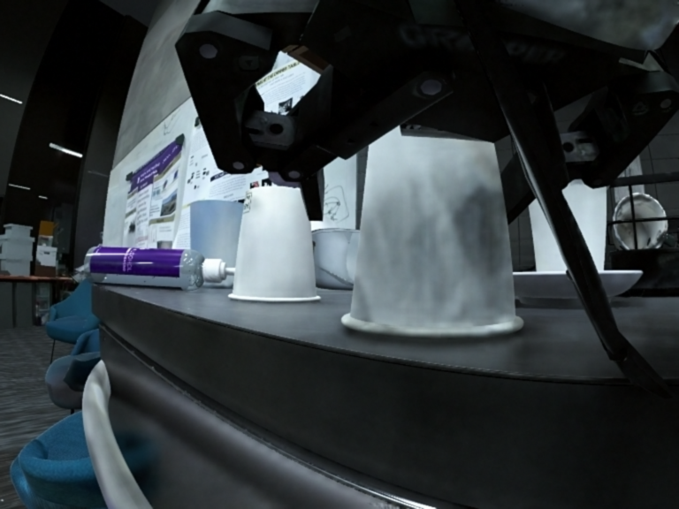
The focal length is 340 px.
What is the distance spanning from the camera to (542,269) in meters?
0.24

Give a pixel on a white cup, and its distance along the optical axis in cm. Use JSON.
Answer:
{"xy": [463, 285], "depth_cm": 11.0}

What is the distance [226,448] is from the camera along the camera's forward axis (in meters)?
0.13

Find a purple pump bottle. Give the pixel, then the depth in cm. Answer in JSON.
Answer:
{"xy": [177, 266], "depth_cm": 34.2}

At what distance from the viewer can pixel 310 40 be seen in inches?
2.65

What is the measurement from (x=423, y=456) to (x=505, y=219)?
0.09 meters

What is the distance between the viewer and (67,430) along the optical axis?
0.66 metres

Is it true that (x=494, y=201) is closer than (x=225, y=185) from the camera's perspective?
Yes

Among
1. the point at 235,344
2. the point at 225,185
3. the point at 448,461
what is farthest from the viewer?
the point at 225,185

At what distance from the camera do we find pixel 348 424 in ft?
0.31

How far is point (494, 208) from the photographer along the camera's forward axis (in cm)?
11.9

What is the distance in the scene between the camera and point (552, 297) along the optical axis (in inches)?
8.39

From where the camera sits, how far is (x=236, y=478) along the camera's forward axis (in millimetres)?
121

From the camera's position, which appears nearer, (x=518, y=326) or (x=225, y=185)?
(x=518, y=326)

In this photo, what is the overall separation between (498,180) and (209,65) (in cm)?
11.2

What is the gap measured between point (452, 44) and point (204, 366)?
0.527 ft

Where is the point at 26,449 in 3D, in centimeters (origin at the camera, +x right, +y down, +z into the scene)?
(-60.4, 37.6, 38.1)

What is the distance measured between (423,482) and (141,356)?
20.7 centimetres

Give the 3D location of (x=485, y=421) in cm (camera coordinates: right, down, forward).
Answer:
(3.4, 3.9, 6.9)
